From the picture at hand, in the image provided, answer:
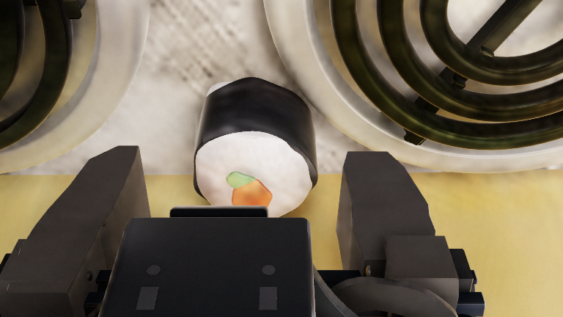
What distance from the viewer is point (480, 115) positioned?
0.586ft

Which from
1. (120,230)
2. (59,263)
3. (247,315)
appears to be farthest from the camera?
(120,230)

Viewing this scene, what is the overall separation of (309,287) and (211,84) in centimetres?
11.7

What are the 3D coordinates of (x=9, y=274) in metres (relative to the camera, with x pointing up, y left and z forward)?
(-0.022, 0.052, 0.126)

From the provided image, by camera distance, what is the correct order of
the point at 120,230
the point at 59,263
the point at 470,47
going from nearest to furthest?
1. the point at 59,263
2. the point at 120,230
3. the point at 470,47

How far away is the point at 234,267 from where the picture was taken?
0.298 ft

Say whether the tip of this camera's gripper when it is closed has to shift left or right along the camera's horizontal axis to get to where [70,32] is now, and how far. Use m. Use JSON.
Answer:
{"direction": "left", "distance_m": 0.042}

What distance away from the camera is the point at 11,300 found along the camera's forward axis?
0.406ft

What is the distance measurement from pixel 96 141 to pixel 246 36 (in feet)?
0.211

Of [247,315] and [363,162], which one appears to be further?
[363,162]

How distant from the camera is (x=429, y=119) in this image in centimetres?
18.3

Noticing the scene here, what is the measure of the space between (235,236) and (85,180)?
0.223ft

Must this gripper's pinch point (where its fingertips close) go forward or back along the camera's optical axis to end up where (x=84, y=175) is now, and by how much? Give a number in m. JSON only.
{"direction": "back", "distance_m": 0.018}

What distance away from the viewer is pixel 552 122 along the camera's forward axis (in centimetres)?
18.4

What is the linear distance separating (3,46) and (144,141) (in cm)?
6.0

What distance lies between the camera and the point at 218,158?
0.587 ft

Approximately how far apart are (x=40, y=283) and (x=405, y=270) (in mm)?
68

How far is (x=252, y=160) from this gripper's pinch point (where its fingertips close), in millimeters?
10

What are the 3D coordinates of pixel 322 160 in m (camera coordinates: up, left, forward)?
(-0.001, -0.014, 0.219)

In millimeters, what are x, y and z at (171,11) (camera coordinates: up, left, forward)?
(39, 29, 177)

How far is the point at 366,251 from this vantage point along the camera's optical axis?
0.135 metres

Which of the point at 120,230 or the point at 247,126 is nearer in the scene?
the point at 120,230

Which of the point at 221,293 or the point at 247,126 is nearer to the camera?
the point at 221,293

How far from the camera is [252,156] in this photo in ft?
0.585

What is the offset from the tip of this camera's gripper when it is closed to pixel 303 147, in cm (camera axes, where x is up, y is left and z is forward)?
(1.0, -1.6, 0.8)

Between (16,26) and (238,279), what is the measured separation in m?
0.103

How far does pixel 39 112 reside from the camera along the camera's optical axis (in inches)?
7.01
